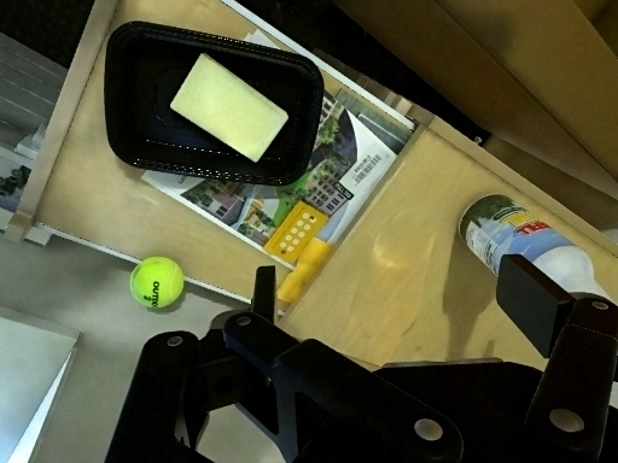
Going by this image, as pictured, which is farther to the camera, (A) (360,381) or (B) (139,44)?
(B) (139,44)

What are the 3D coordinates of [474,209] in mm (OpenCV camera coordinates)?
(222, -30, 557)

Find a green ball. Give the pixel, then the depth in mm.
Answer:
(150, 289), 516 mm

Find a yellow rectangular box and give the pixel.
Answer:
(307, 224)

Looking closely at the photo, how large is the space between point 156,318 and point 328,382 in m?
0.62

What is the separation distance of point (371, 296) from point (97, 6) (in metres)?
0.49

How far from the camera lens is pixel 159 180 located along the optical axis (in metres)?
0.51

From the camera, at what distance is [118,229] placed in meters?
0.54

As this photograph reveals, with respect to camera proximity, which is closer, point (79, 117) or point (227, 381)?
point (227, 381)

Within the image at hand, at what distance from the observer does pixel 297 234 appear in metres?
0.58

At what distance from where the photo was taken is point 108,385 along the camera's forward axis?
51.1cm

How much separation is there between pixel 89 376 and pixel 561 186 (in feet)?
3.28

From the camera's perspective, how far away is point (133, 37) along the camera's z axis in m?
0.41

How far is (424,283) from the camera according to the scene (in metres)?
0.63

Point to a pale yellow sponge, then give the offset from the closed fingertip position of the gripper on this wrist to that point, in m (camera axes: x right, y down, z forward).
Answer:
(229, 113), offset (-0.118, -0.145, 0.287)

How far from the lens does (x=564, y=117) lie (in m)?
0.58

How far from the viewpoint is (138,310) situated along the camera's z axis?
0.64 metres

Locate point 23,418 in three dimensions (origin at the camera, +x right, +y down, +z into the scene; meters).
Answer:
(-0.387, 0.254, 0.563)

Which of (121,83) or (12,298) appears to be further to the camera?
(12,298)

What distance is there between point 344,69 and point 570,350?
76.9 centimetres
